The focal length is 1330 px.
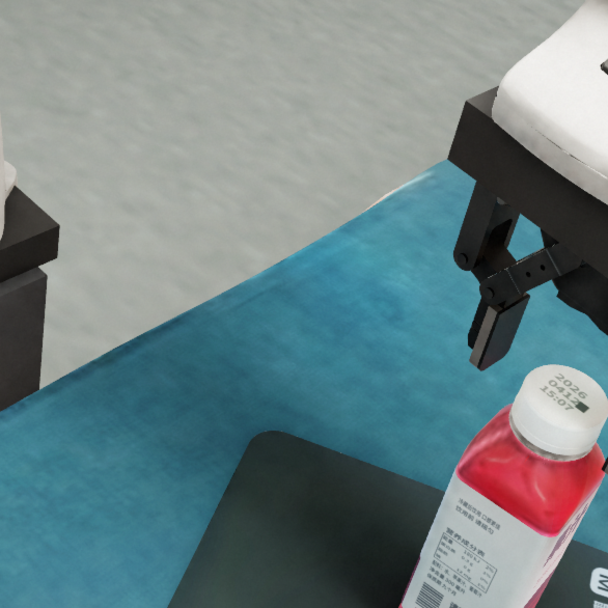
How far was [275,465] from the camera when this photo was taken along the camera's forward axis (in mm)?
762

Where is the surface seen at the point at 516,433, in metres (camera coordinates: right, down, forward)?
(0.094, 0.057, 0.581)

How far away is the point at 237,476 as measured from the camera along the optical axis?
75.0 cm

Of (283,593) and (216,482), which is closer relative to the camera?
(283,593)

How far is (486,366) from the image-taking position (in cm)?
60.2

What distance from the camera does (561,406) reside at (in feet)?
1.874

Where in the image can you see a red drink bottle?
(494, 549)

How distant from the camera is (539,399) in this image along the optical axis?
0.571 m

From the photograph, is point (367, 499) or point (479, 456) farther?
point (367, 499)

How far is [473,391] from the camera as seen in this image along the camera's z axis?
840 millimetres

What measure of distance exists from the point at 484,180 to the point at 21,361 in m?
0.497

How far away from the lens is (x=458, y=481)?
60.3 cm

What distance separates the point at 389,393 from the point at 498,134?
39.4cm

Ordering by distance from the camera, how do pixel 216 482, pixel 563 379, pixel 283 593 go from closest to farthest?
pixel 563 379 < pixel 283 593 < pixel 216 482

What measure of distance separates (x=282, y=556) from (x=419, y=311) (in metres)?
0.234

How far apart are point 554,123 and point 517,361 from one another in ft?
1.528

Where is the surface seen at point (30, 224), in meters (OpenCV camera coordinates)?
(-0.170, -0.049, 0.839)

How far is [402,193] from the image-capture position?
3.217 feet
